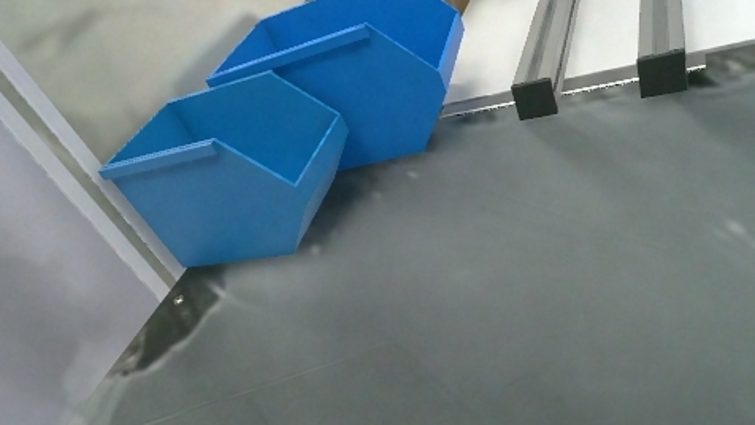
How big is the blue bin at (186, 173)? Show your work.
Real size ≈ 16.9 cm
Edge pixels: (164, 243), (311, 96)
Size in pixels = √((311 - 164)² + (243 - 96)²) = 208 px
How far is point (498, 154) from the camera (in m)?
0.440
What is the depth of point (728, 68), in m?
0.408
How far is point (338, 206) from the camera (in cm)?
47.4
